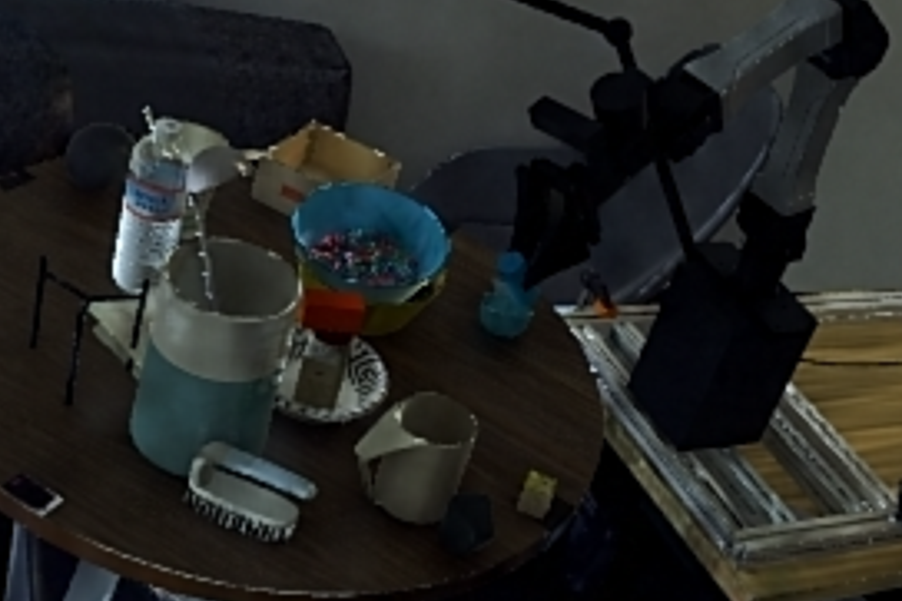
[request] I'm wondering whether the beige mug at pixel (416, 429) is less wide than 0.2 meters.
(1) No (2) Yes
[reply] 2
[request] So how far away from us is the beige mug at pixel (416, 429) in this picture?
(1) 1.5 meters (2) 3.2 meters
[reply] 1
